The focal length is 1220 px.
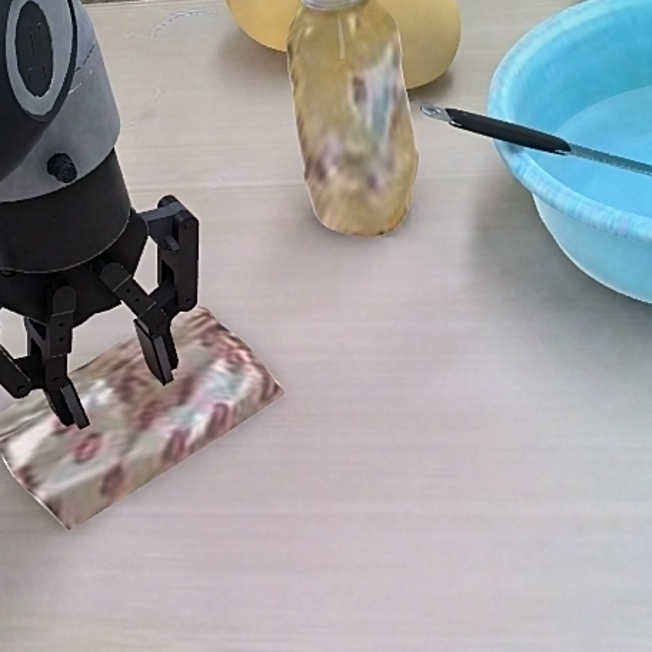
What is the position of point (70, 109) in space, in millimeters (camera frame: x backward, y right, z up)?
(-522, -108, 91)

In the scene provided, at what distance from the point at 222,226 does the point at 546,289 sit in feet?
0.730

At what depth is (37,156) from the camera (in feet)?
1.719

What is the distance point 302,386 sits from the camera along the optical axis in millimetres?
693

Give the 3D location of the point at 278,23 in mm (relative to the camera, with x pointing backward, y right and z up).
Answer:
(-901, -35, 219)

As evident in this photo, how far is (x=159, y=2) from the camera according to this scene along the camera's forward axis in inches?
41.67

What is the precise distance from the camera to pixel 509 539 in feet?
1.952

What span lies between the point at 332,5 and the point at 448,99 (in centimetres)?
21.2

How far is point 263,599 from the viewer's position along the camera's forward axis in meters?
0.587

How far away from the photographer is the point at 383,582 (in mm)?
586

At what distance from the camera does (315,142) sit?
748mm

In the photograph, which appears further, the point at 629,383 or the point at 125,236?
the point at 629,383

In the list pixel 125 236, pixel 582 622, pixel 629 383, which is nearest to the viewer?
pixel 582 622

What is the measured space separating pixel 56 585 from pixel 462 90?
0.478 metres

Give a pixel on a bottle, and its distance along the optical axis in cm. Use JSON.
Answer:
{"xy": [346, 50], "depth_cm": 70.5}

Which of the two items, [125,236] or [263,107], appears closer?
[125,236]

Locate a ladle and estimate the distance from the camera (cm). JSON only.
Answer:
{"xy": [483, 123], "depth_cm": 66.6}

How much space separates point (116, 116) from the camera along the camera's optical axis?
0.560 metres

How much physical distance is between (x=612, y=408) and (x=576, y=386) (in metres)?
0.025
